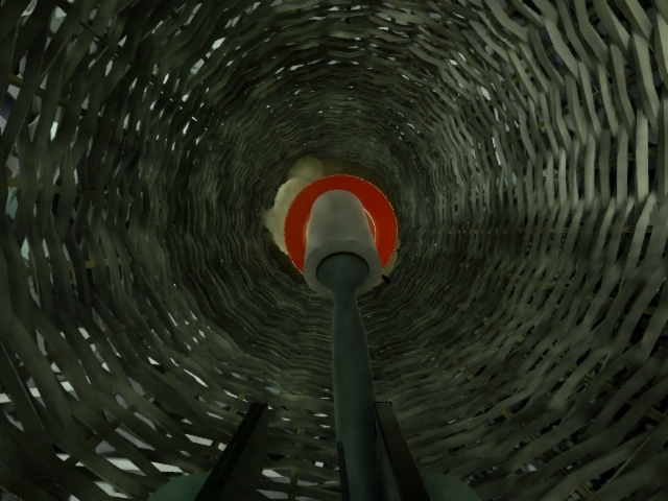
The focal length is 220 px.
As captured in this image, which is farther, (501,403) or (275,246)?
(275,246)

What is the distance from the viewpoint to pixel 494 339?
0.133 m

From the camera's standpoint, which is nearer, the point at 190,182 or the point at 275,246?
the point at 190,182

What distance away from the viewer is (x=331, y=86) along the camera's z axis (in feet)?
0.599

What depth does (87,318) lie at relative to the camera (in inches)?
3.30

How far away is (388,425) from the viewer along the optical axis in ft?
0.228

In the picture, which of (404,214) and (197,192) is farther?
(404,214)

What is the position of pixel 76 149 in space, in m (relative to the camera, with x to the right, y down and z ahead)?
(-0.103, -0.040, 0.086)

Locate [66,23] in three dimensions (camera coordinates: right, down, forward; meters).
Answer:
(-0.090, -0.076, 0.072)

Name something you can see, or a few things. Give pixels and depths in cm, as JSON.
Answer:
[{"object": "utensil", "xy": [341, 219], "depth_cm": 17.4}, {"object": "wicker basket", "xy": [247, 267], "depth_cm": 21.3}]

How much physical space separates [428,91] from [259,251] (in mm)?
223

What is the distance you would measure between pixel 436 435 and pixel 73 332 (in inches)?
6.22

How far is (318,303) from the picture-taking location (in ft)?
0.815

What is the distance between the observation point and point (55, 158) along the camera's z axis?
0.081 m

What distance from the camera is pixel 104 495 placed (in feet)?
0.204

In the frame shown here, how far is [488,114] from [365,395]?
186mm

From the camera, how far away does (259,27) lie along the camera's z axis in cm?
12.2

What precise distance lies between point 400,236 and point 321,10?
0.225 meters
